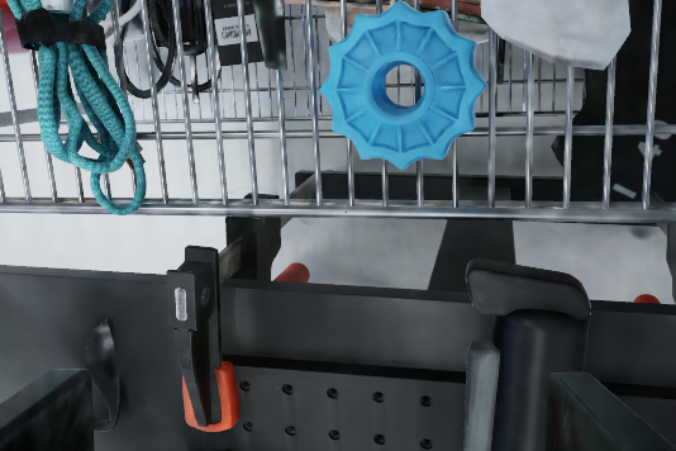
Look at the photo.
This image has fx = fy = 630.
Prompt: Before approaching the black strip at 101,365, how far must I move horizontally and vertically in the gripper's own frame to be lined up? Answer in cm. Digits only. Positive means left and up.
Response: [14.8, -7.2]

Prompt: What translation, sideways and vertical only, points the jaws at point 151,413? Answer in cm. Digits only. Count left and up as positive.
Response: [12.0, -10.4]

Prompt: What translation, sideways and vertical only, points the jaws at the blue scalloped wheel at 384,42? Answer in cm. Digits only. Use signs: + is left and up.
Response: [-2.0, 10.9]

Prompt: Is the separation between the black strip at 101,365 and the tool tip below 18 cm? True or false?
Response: False

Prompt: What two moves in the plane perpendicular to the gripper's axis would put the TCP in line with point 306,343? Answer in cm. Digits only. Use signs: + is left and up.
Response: [2.1, -5.1]

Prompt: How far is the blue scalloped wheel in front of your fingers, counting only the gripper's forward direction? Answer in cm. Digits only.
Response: 18.3

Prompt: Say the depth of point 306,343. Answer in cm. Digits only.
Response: 35.4

